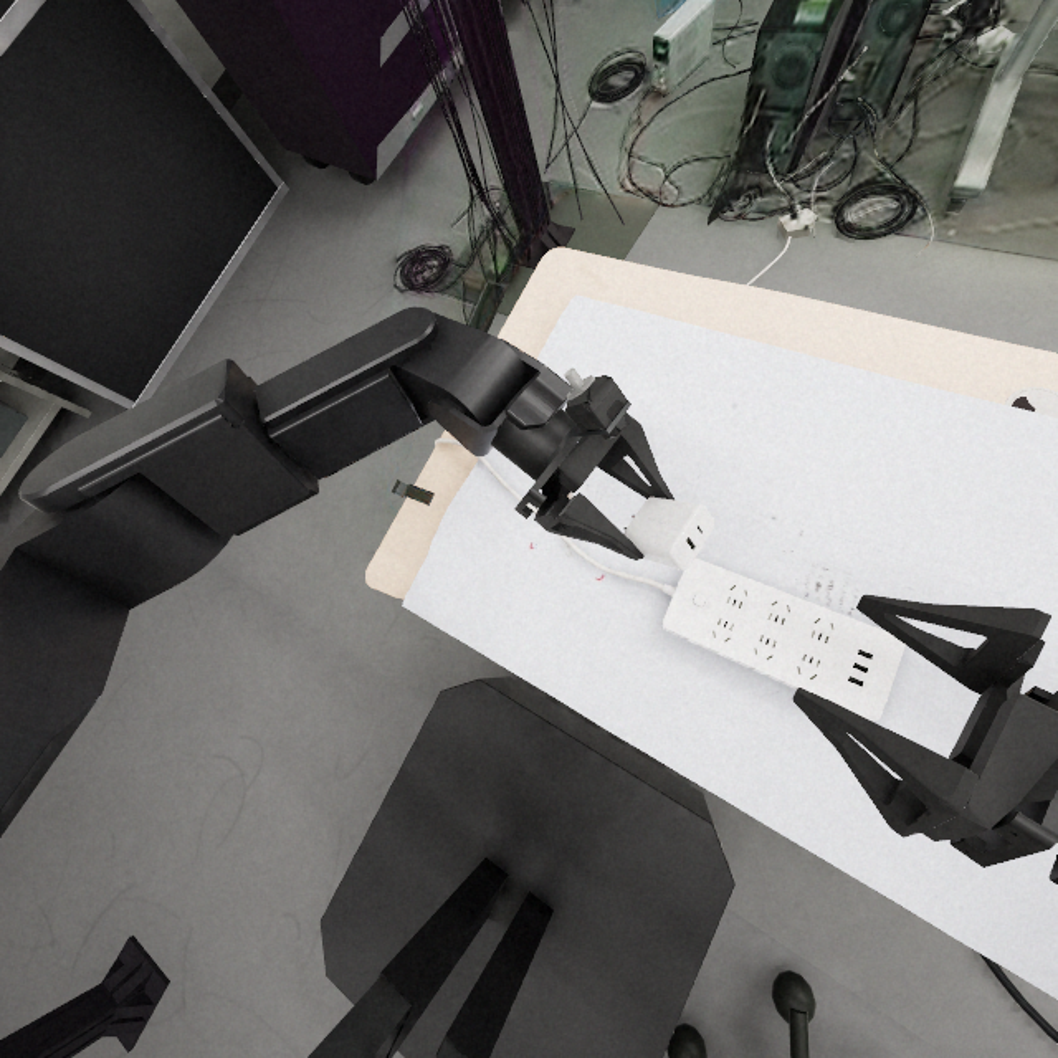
Calculate the distance from the white usb wall charger near (660, 539) to the white power strip near (743, 622). I need it in centimeters.
22.1
For my lab report, what is the width of the white usb wall charger in centimeters?
5.6
The white power strip near (743, 622) and the white usb wall charger: which is further from the camera?
white power strip
